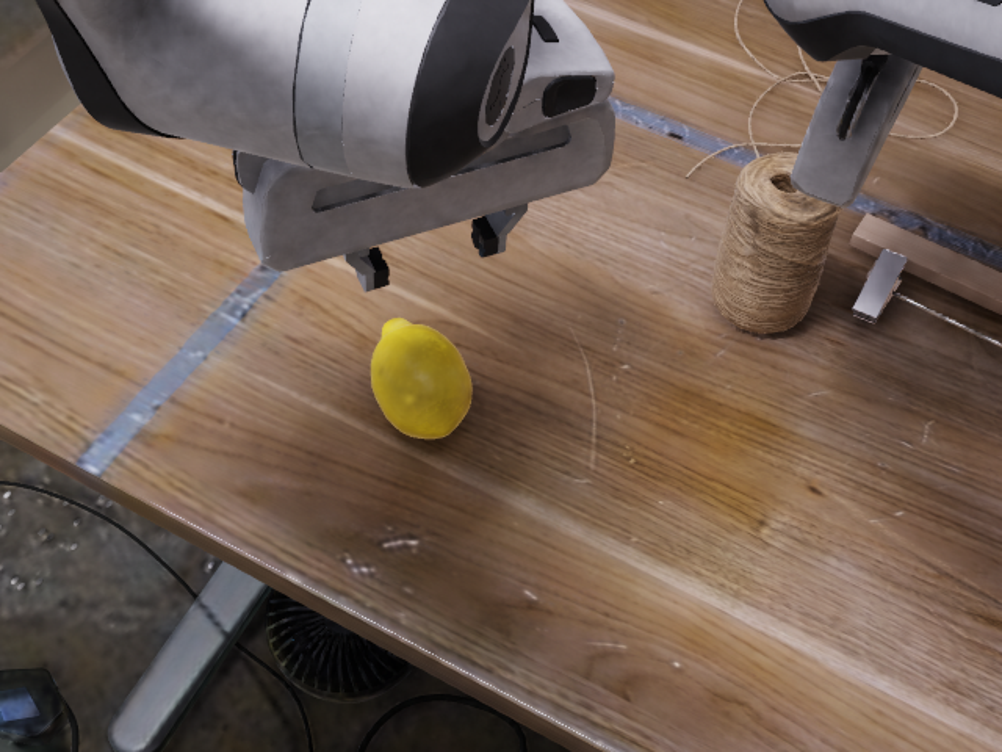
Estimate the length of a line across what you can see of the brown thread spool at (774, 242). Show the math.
Real size ≈ 6.9 cm
Opposite edges: (723, 227), (826, 258)
Size in pixels = √((826 − 723)² + (258 − 227)²) = 108 px
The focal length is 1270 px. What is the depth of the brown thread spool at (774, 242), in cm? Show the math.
Distance from the camera = focal length × real size / size in pixels = 1270 × 6.9 / 108 = 81.1 cm
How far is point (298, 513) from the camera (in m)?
0.77
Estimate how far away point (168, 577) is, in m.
1.69
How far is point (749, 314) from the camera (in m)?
0.85
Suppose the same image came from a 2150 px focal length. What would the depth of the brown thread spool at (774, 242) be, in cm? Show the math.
Distance from the camera = focal length × real size / size in pixels = 2150 × 6.9 / 108 = 137.4 cm
